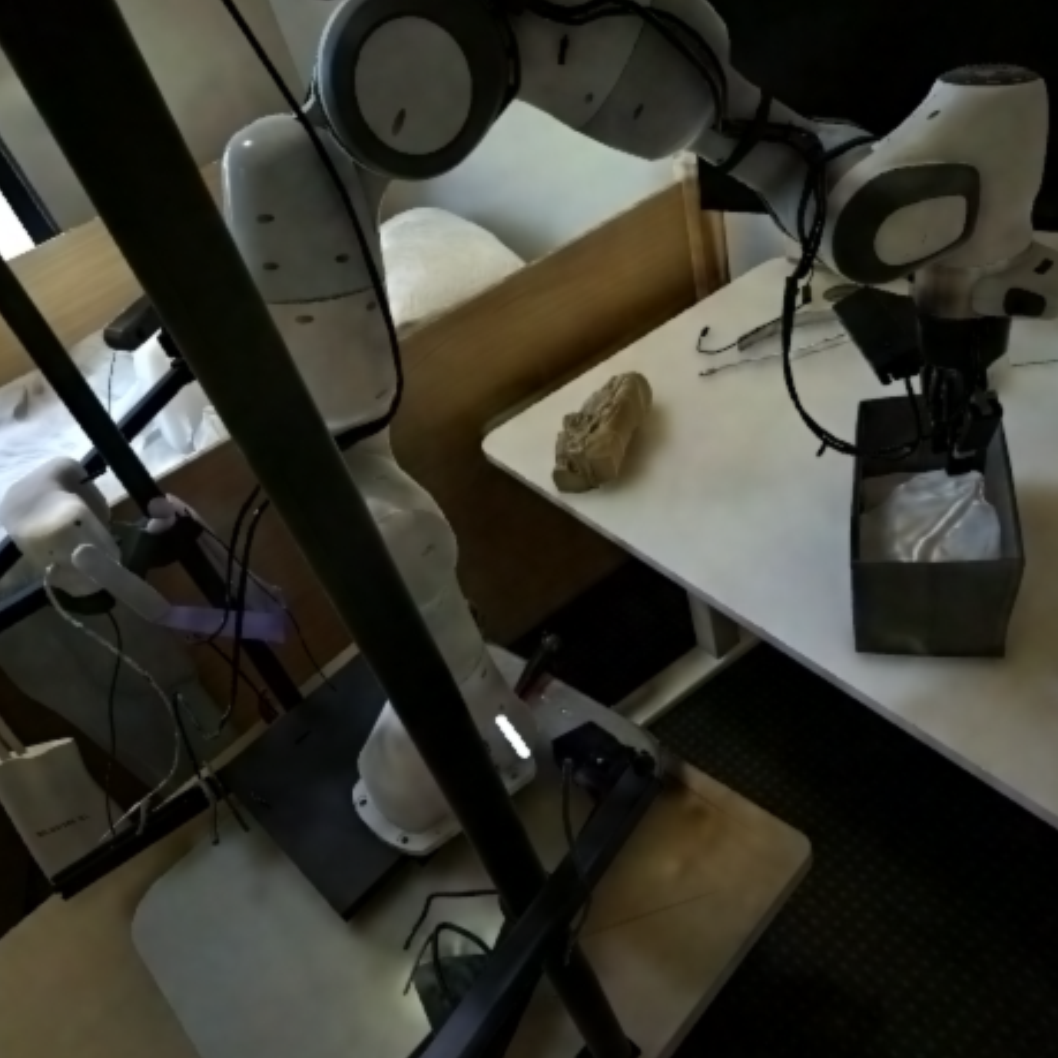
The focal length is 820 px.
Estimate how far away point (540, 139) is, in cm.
201.8
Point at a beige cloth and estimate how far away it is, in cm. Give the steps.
Pixel: (577, 450)
Edge pixels: (569, 493), (624, 371)
Size in pixels = sqrt((624 - 569)^2 + (493 - 371)^2) = 134 px
Physical size: about 20.9 cm
Depth = focal length * physical size / size in pixels = 820 * 20.9 / 134 = 127.9 cm
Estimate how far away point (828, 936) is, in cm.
145.3
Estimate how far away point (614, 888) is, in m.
0.815
